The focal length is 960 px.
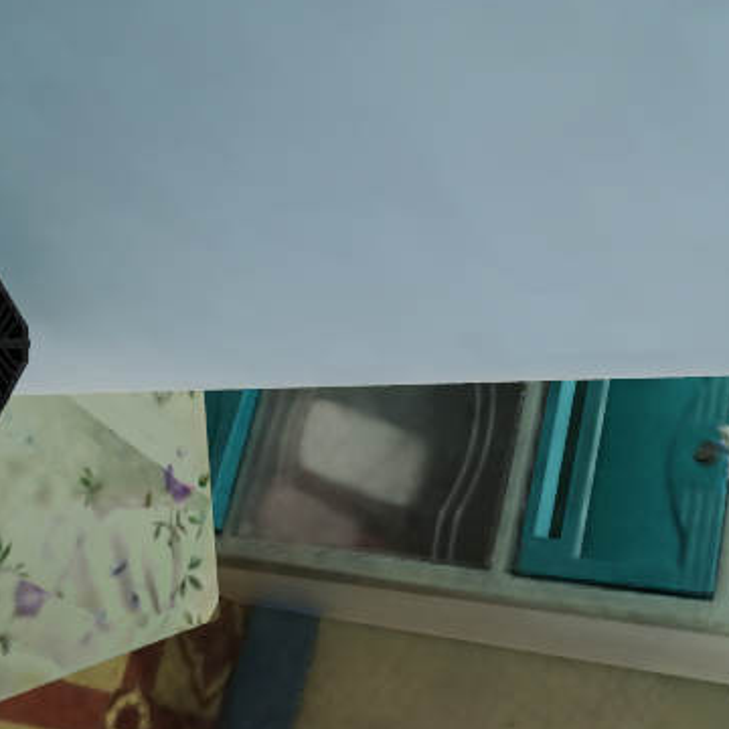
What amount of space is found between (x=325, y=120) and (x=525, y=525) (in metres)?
0.845

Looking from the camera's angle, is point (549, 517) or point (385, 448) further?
point (385, 448)

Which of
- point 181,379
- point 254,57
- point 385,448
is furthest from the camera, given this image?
point 385,448

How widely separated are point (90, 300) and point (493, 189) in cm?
9.7

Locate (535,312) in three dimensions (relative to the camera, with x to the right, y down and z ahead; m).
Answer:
(0.026, -0.008, 0.155)

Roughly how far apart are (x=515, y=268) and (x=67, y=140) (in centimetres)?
6.9

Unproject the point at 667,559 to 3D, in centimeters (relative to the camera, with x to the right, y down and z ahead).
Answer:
(26.1, 17.1, 85.0)

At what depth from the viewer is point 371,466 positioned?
106.8 centimetres

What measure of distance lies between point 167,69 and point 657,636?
0.876 m

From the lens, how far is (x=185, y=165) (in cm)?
14.3

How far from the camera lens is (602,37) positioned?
0.343 feet

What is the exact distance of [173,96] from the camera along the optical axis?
13.0cm

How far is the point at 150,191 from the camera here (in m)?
0.152

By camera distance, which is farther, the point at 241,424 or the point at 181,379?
the point at 241,424

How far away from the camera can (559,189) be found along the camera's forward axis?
12.7cm

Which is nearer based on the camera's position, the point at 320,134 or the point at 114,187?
the point at 320,134

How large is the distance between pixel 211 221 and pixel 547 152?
0.057 meters

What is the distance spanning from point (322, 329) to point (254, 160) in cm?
4.7

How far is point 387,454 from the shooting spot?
3.489ft

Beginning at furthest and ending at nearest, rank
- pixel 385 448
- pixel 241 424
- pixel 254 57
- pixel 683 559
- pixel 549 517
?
pixel 241 424 > pixel 385 448 > pixel 549 517 > pixel 683 559 > pixel 254 57

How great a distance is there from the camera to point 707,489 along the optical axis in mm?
859

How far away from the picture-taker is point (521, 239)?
0.455 ft

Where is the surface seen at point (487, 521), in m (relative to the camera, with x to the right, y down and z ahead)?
(0.121, 0.157, 0.962)
